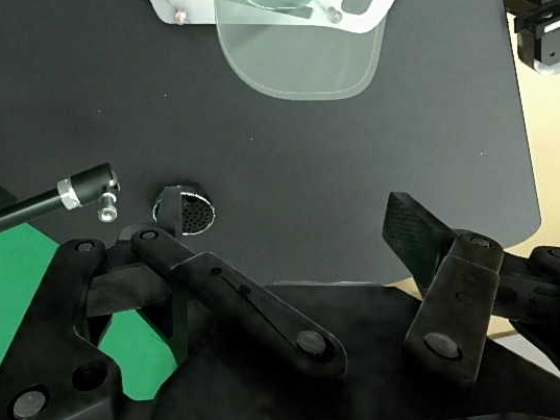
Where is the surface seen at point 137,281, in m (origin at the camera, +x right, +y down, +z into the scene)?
(-0.044, 0.021, 0.105)

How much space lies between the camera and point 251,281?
0.088 metres

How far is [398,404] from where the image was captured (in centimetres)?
7.5

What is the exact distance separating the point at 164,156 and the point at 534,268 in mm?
435

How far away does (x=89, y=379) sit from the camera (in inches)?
2.70

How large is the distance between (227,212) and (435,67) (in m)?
0.335

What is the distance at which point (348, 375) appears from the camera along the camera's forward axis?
0.079 metres

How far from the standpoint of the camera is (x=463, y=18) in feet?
1.351

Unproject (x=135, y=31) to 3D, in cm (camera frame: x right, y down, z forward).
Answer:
(-15.9, -19.4, 35.1)

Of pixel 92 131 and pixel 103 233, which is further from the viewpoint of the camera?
pixel 103 233

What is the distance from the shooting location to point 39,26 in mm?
326

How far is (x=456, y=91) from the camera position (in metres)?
0.480

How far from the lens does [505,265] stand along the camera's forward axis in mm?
128

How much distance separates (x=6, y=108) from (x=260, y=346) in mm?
483

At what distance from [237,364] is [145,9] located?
1.239 ft

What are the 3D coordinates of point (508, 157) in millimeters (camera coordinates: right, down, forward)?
(296, -80, 577)

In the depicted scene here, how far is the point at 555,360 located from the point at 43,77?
46.9 cm

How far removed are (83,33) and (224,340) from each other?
39.5 cm

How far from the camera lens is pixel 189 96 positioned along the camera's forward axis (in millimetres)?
420
